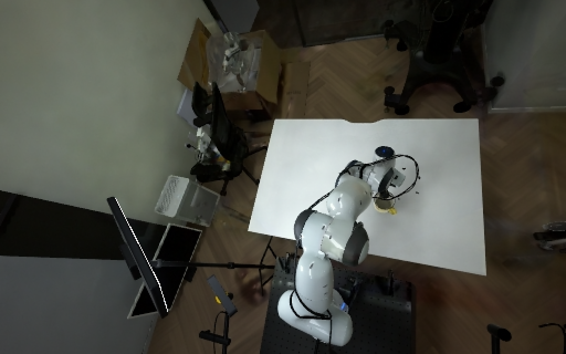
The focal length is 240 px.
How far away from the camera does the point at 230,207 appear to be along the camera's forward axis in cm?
242.0

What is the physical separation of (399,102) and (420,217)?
1174 millimetres

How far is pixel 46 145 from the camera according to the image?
141.5 centimetres

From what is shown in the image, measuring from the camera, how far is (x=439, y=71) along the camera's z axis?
6.371ft

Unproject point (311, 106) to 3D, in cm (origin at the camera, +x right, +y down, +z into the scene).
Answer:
(30.1, -74.9, 253.1)

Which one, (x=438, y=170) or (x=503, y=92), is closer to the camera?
(x=438, y=170)

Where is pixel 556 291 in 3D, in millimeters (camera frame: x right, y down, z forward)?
(1700, 711, 1474)

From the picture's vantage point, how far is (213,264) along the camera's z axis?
109.4 cm

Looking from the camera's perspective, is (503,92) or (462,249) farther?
(503,92)

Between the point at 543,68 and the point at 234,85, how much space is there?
2.41m

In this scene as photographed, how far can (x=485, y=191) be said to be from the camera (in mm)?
1770

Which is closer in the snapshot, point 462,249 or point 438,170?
point 462,249

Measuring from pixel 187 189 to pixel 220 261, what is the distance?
75.8 centimetres

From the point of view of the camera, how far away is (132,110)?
74.28 inches

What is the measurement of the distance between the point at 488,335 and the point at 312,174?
1515 millimetres

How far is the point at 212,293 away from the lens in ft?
7.11

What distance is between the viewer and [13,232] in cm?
129.9
